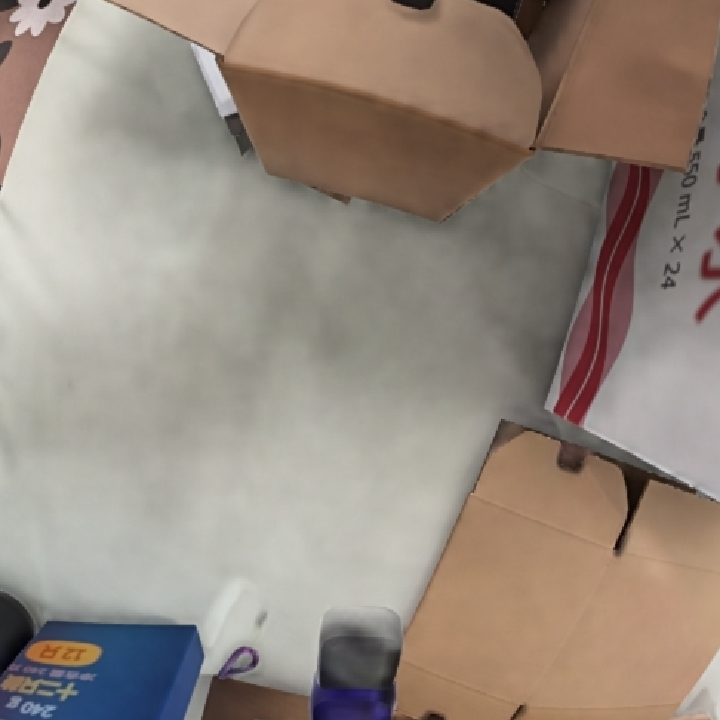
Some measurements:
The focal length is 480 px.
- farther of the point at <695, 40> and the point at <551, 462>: point at <551, 462>
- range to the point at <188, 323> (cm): 28
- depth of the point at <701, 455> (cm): 15
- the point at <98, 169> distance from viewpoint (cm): 26
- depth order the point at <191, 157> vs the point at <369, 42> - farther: point at <191, 157>
